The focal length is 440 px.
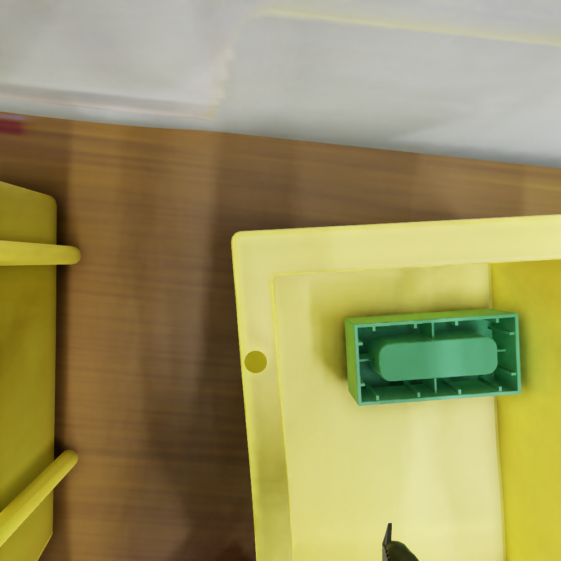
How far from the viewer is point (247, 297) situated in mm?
109

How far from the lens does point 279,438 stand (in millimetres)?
111

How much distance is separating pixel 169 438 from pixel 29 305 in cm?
7.9

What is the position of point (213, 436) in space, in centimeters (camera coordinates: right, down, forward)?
(-2.9, 6.8, 19.1)

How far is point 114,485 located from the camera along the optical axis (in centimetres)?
19.0

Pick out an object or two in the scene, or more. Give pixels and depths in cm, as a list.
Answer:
- long green block (401,360): 16.6 cm

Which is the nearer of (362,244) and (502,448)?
(362,244)

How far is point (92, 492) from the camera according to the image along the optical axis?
190mm

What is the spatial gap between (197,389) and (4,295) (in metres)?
0.08

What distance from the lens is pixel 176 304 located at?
0.618 ft

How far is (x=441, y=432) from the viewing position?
19.2 centimetres

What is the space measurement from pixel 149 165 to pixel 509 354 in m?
0.16

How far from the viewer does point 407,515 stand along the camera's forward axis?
19.2 centimetres

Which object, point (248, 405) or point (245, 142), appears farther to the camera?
point (245, 142)

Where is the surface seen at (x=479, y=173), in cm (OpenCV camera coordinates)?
(8.7, -4.6, 19.2)

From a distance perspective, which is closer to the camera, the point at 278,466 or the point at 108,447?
the point at 278,466

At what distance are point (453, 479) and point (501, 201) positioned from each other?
0.403 feet

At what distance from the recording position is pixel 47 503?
0.598ft
